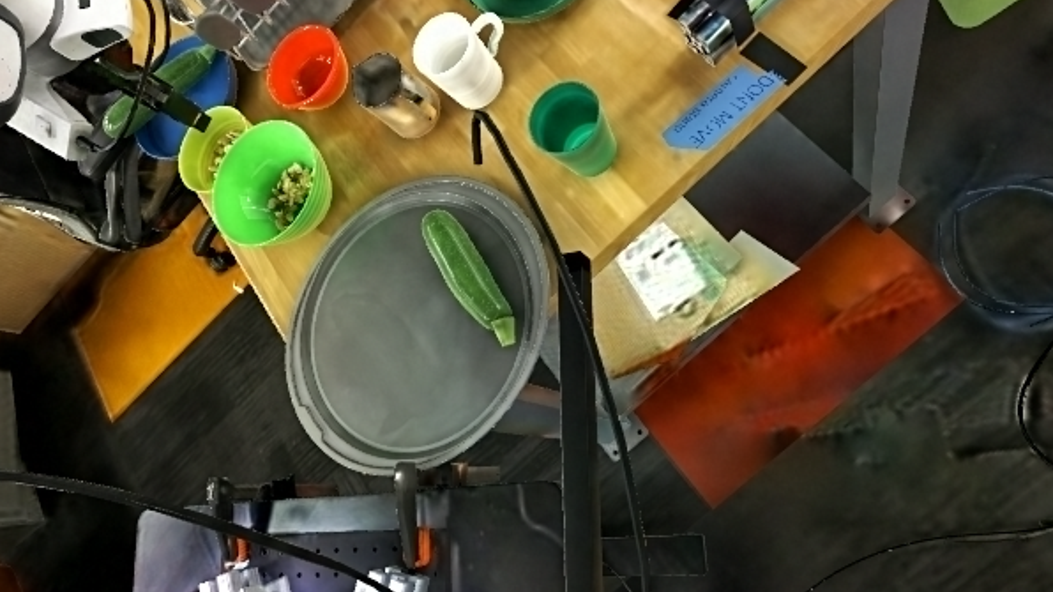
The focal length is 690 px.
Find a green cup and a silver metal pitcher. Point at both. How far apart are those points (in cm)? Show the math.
Green cup: at (566, 138), depth ≈ 74.0 cm
Silver metal pitcher: at (409, 98), depth ≈ 74.8 cm
Offset in the image plane ≈ 17.7 cm
Depth offset = 74.8 - 74.0 = 0.8 cm
Distance = √(offset in the image plane² + depth offset²) = √(17.7² + 0.8²) = 17.7 cm
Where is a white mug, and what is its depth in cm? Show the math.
Pixel: (477, 83)
Edge pixels: (413, 60), (496, 60)
Size in the image = 496 - 413 = 83 px
Real size ≈ 9.0 cm
Distance from the camera = focal length × real size / size in the image = 690 × 9.0 / 83 = 74.8 cm
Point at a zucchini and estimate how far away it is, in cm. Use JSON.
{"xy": [470, 276], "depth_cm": 72.3}
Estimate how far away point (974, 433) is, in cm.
123.0
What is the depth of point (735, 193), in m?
1.32
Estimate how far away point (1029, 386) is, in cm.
120.9
